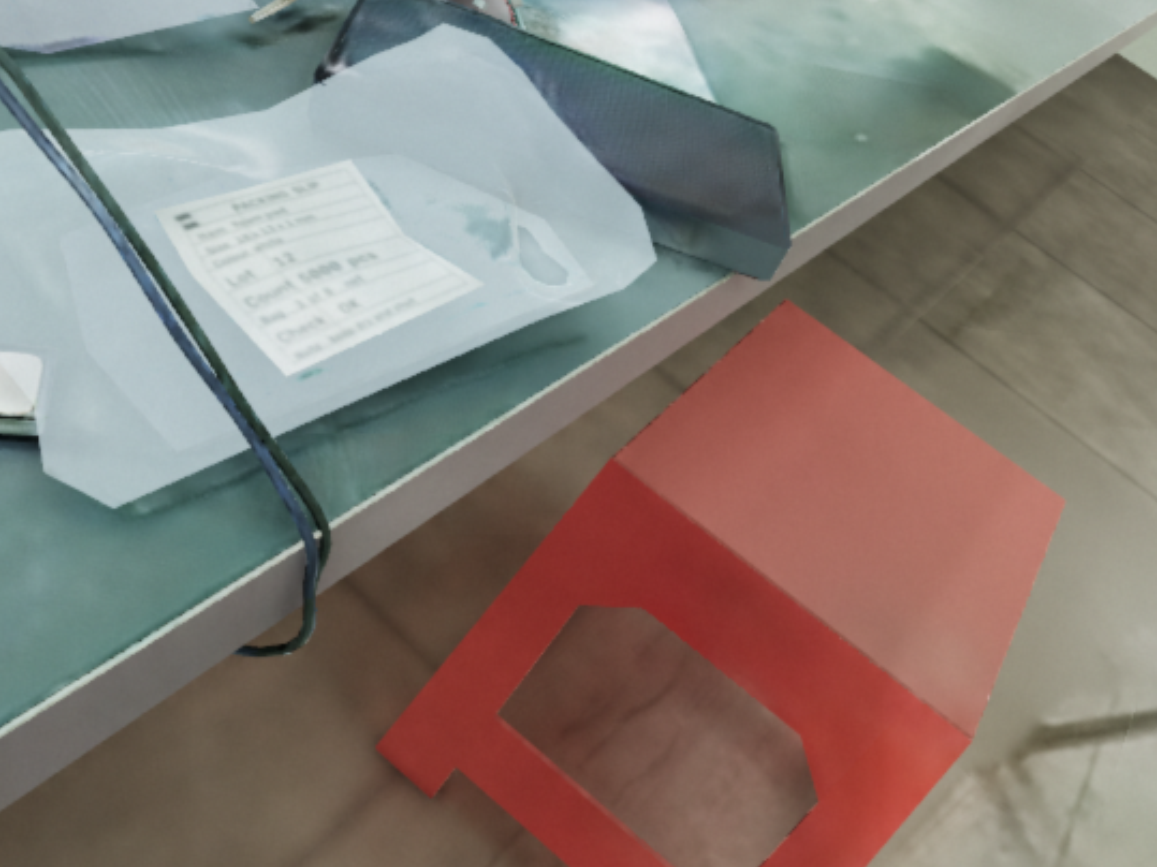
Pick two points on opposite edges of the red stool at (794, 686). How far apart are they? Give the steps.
Actual size ≈ 30.9 cm
Endpoints: (573, 506), (927, 794)
Apparent size = √((927 − 573)² + (794 − 506)²) = 456 px
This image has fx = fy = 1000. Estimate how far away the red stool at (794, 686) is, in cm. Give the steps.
Depth = focal length × actual size / apparent size = 1000 × 30.9 / 456 = 67.8 cm
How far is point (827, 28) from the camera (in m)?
0.53
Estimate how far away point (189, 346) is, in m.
0.20
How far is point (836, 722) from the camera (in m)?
0.68
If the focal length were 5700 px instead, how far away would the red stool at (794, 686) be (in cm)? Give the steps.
Depth = focal length × actual size / apparent size = 5700 × 30.9 / 456 = 386.2 cm
